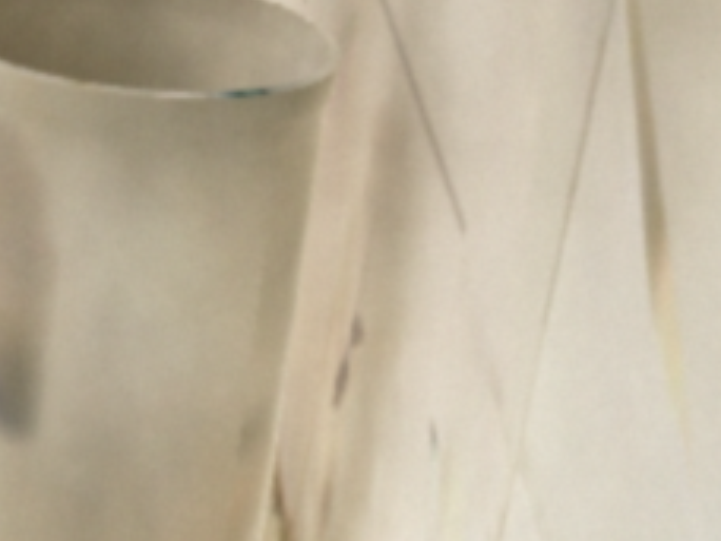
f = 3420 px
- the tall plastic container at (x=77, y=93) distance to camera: 0.705 m
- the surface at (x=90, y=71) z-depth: 0.791 m
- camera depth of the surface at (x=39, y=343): 0.731 m
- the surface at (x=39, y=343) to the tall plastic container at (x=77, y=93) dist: 0.059 m
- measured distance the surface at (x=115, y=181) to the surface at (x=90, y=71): 0.083 m
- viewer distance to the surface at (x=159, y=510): 0.749 m
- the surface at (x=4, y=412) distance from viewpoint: 0.741 m
